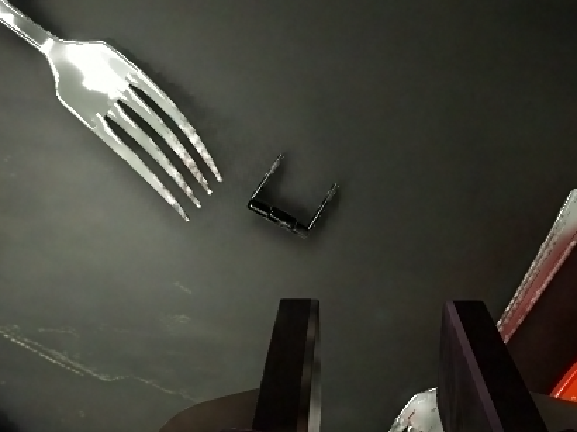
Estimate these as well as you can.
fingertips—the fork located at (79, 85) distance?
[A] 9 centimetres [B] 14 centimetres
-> B
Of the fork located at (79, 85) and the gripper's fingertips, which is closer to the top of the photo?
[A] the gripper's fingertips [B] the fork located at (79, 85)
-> B
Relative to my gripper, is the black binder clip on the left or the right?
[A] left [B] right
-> A
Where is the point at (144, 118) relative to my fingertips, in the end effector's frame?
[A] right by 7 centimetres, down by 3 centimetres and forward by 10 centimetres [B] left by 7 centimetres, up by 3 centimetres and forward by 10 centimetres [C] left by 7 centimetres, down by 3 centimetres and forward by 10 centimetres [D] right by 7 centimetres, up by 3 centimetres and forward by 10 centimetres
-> B
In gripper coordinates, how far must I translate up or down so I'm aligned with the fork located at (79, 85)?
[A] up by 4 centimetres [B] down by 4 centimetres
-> A
